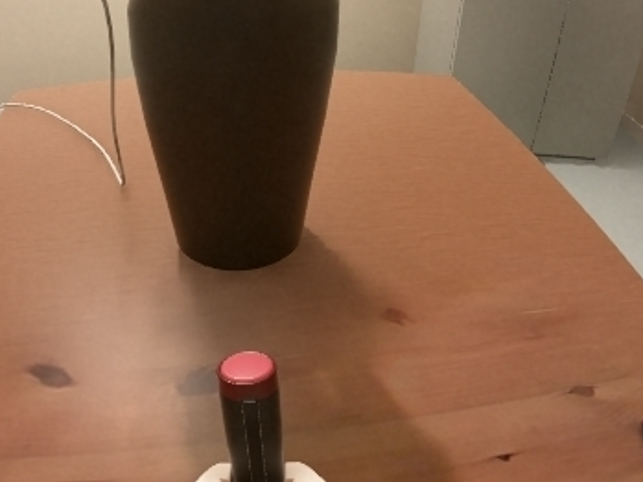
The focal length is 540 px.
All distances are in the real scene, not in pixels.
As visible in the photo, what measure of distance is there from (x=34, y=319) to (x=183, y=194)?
0.542ft

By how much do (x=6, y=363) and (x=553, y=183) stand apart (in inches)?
24.82

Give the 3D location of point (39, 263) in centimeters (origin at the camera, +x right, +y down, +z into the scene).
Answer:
(-26.4, 1.7, 46.4)

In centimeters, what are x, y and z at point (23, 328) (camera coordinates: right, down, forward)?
(-24.6, 6.7, 39.8)

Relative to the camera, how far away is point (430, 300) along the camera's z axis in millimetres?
455

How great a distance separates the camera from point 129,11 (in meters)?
0.347

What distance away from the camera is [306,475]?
11.8 cm

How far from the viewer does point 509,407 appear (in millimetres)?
368

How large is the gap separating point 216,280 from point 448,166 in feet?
1.105

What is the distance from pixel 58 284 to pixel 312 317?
0.228 metres

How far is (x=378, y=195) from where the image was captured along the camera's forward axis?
0.585m

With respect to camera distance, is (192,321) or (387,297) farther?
(387,297)

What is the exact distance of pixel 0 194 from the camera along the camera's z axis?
1.837 feet

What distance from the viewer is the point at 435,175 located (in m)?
0.631

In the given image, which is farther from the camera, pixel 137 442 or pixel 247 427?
pixel 137 442

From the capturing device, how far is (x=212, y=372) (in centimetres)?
37.9

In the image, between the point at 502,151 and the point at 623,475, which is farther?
the point at 502,151
